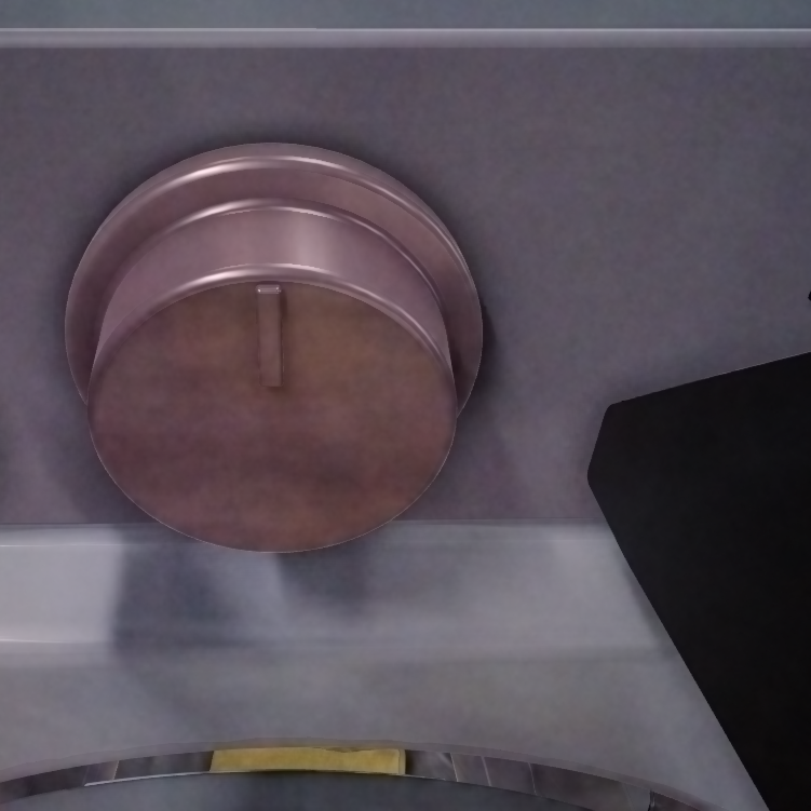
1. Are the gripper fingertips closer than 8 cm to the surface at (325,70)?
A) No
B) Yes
B)
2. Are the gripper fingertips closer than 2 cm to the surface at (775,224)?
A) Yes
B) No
B)
